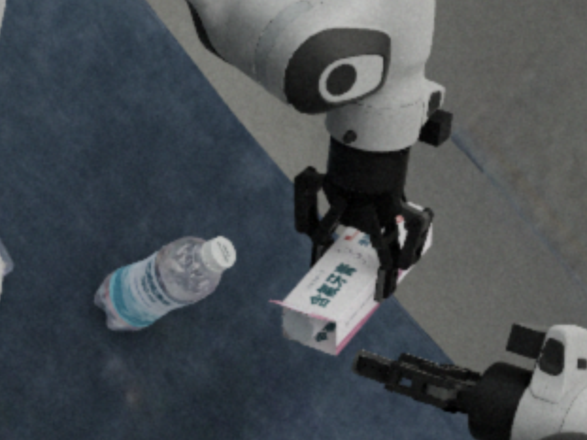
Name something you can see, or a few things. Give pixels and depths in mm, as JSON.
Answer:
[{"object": "clear water bottle", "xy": [138, 297], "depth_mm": 4572}]

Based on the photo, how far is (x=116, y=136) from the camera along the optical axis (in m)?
4.713

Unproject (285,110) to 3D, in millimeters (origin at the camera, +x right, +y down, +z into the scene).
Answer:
(-9, -136, 5985)

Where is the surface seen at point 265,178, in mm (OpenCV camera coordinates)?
(-28, -42, 4833)

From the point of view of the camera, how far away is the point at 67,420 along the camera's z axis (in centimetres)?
454.5

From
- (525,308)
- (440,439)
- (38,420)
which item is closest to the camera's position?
(38,420)

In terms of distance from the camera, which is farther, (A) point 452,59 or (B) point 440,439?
(A) point 452,59

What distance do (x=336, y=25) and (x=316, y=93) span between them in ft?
0.209

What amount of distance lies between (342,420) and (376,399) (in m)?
0.058

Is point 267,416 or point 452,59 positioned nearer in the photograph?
point 267,416

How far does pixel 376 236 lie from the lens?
4470 mm

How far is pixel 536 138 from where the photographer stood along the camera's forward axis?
628.5cm

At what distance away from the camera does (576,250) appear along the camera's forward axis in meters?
6.263

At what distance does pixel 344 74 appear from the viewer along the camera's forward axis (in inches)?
169.79

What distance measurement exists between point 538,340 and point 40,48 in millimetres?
695

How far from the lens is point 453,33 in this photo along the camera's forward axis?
624.5cm

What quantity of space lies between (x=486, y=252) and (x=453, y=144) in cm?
14.6

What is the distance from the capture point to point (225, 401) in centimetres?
469.2
